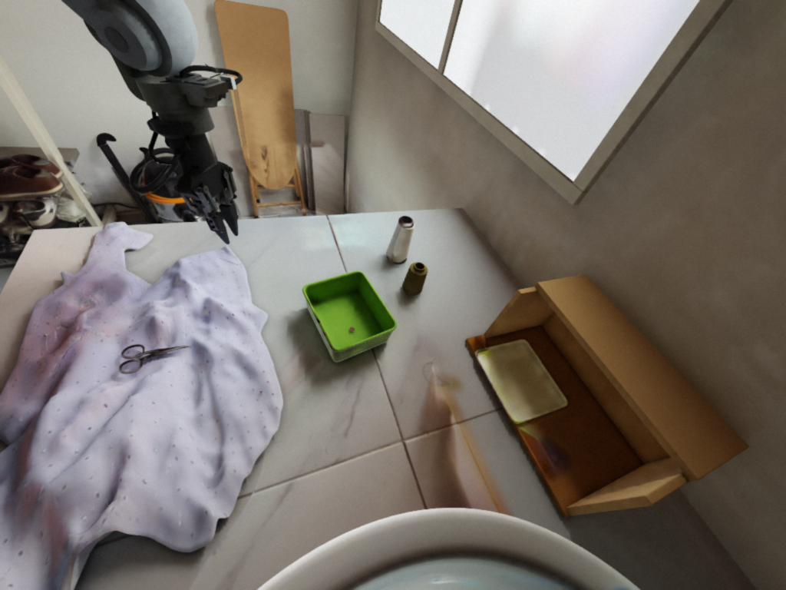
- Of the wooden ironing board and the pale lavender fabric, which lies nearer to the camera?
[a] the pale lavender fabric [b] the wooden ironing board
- [a]
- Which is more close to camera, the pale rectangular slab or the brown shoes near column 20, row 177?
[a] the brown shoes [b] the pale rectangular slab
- [b]
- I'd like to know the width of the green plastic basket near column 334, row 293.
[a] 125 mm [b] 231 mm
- [a]
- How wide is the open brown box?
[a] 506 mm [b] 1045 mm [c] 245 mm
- [c]
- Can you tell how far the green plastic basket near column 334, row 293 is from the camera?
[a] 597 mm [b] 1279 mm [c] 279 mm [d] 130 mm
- [a]
